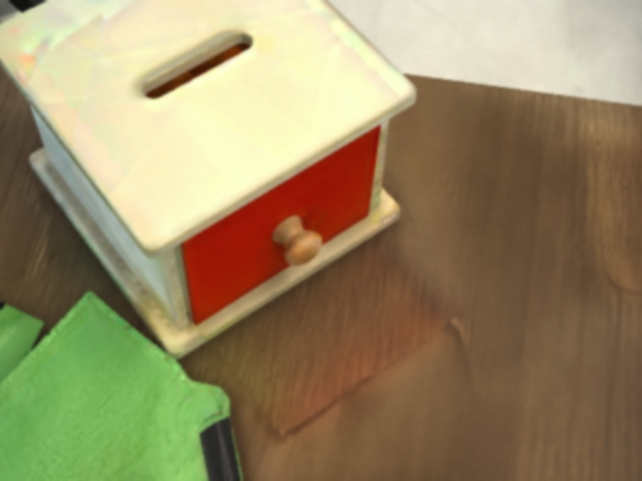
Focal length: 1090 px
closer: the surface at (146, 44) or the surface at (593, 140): The surface at (146, 44).
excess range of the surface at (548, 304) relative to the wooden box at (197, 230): 10.2 centimeters.
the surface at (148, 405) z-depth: 53.3 centimeters.
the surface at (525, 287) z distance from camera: 57.8 centimeters.
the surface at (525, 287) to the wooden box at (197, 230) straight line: 19.5 centimeters.
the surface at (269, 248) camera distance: 54.0 centimeters.
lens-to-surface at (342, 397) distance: 54.4 centimeters.
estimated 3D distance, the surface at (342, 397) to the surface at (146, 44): 19.7 centimeters.
